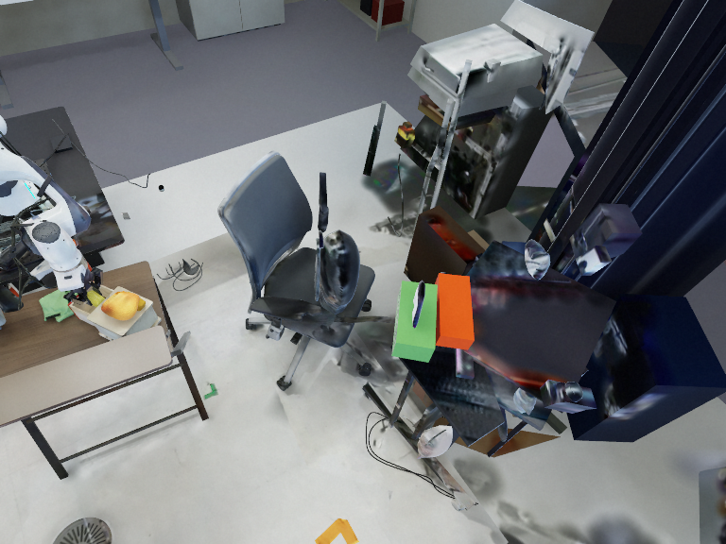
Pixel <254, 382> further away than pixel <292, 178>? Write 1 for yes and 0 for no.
1

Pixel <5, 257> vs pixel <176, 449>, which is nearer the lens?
pixel <5, 257>

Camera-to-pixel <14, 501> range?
about 1.85 meters

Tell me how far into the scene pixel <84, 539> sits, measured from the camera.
about 1.79 meters

